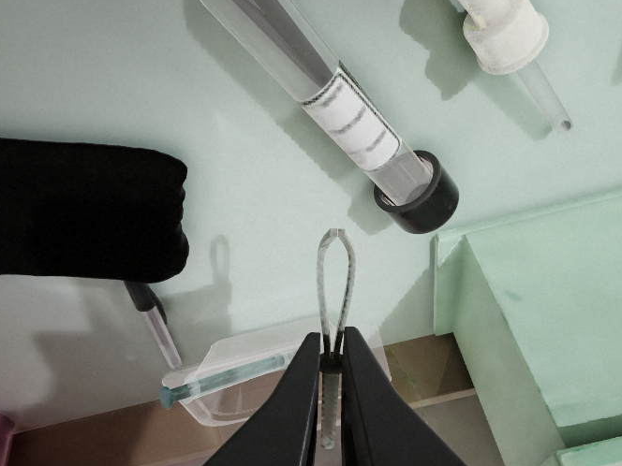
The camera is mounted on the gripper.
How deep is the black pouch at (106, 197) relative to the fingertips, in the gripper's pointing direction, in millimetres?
63 millimetres forward.

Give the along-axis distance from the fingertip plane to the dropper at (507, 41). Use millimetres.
About 63 millimetres.

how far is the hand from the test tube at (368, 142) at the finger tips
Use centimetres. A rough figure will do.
My estimate: 8 centimetres.

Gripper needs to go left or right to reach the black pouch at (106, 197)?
The answer is left.

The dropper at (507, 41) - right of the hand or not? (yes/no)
Yes

